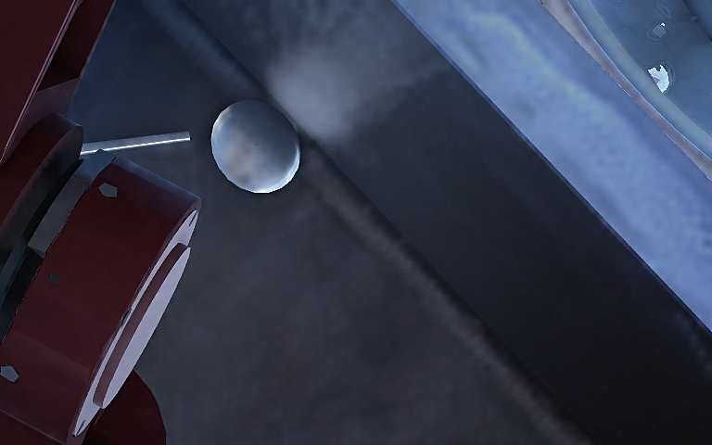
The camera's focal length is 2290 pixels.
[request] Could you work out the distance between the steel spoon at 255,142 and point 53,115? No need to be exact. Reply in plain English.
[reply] 27 cm or so.
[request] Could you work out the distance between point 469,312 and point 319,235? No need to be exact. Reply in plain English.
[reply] 5 cm or so.
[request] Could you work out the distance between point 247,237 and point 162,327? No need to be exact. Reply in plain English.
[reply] 4 cm or so.
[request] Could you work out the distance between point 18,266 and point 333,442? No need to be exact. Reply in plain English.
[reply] 29 cm or so.
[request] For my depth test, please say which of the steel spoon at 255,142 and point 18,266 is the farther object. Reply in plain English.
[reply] Farther: the steel spoon at 255,142
